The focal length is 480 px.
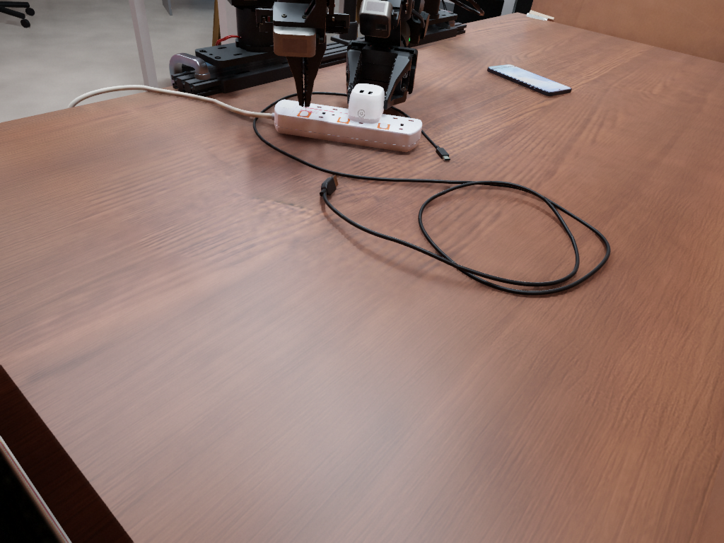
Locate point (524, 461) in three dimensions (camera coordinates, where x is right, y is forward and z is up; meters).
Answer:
(0.104, 0.309, -0.121)

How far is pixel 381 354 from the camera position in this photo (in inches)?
14.47

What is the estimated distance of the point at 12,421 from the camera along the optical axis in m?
0.298

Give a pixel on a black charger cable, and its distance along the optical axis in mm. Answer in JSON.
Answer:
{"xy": [470, 274], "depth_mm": 449}

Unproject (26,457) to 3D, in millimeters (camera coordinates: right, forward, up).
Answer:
(-195, 281, -108)

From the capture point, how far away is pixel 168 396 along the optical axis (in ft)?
1.054

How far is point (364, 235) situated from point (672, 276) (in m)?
0.309

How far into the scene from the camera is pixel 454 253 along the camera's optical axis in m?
0.479

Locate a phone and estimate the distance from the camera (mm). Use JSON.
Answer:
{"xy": [557, 89], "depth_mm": 902}

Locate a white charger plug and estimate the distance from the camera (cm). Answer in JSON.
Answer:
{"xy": [370, 97], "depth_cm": 62.8}

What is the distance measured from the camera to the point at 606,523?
0.927 feet

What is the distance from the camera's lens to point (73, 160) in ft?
1.806

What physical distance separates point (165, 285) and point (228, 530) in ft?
0.699

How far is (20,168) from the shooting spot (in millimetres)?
527

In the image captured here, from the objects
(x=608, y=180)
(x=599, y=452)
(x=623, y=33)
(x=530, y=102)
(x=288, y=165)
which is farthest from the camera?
(x=623, y=33)

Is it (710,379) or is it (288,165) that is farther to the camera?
(288,165)

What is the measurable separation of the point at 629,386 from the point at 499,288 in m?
0.128

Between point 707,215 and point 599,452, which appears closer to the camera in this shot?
point 599,452

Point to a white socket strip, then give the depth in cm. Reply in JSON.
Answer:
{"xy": [329, 123], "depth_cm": 63.4}

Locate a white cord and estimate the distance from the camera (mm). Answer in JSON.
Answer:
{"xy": [181, 95], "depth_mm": 723}

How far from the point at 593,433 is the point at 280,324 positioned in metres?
0.238

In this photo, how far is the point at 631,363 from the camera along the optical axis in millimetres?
385
